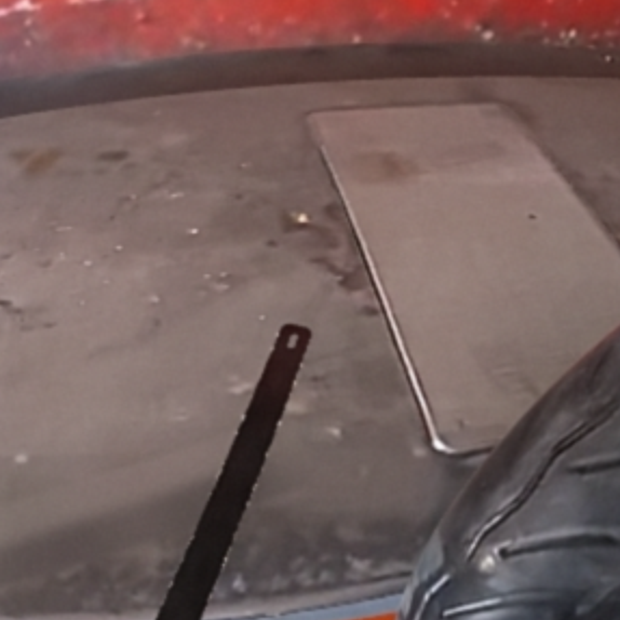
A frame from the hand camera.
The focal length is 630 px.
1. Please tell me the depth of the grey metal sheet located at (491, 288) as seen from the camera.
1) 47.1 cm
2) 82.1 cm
1
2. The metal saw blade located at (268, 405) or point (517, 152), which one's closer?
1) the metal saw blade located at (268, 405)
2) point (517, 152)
1
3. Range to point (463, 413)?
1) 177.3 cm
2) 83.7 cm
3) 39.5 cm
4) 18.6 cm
3
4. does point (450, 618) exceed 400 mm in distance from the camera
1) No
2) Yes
1
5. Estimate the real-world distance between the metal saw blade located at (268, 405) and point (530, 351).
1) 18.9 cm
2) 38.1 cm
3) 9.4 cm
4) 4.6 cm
1
